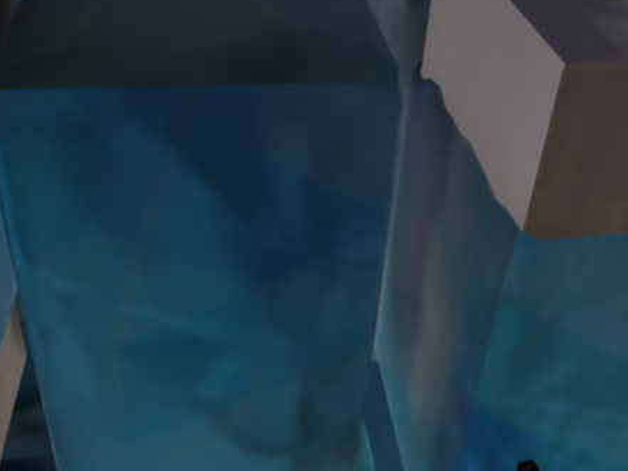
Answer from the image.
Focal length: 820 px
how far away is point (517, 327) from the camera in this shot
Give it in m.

around 0.160 m

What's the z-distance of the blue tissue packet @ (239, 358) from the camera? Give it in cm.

around 15.6 cm

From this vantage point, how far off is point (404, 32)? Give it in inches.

around 8.7 in

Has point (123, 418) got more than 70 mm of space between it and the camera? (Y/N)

Y

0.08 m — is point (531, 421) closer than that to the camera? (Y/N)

N

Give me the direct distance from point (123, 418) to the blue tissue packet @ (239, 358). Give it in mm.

around 28 mm

